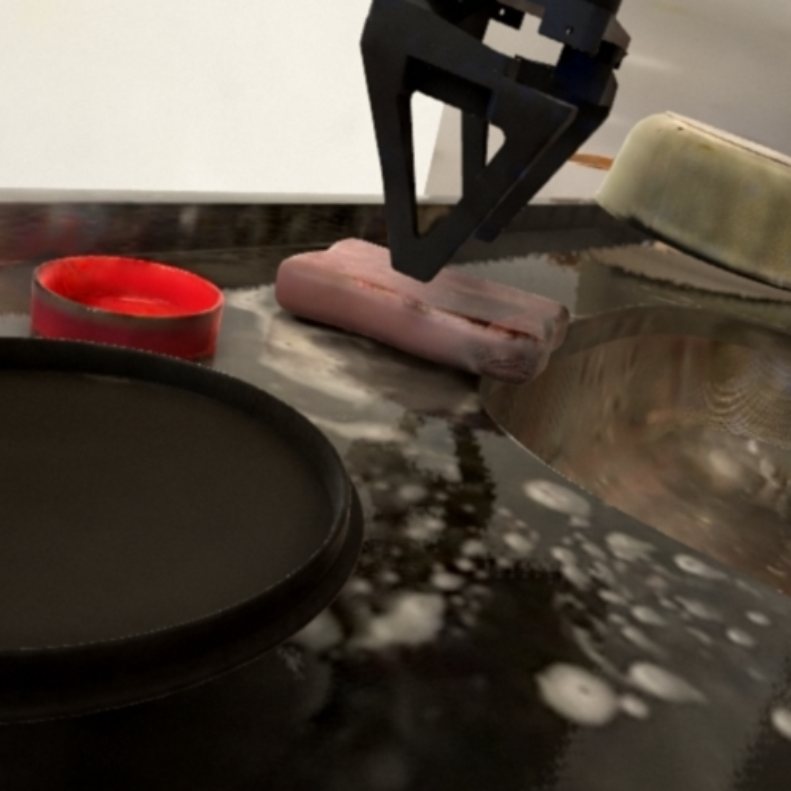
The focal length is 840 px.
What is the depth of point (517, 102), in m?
0.245
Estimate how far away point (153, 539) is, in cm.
13.7
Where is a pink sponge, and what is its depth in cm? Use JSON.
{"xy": [472, 312], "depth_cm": 31.4}
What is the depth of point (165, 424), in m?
0.169
